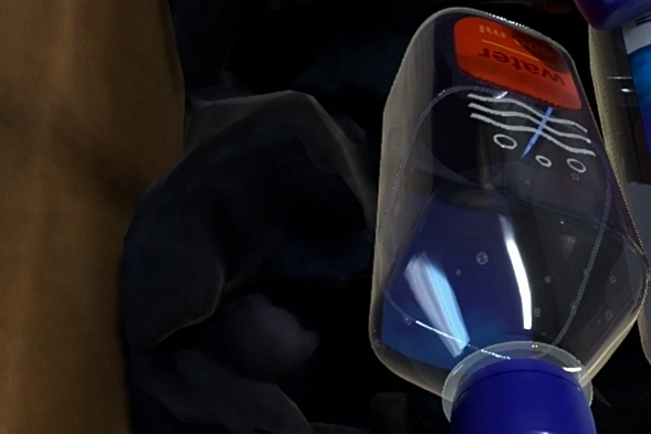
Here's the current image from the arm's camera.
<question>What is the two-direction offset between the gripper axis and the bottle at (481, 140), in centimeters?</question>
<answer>1 left, 6 up</answer>
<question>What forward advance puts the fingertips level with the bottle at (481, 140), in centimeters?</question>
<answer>5</answer>
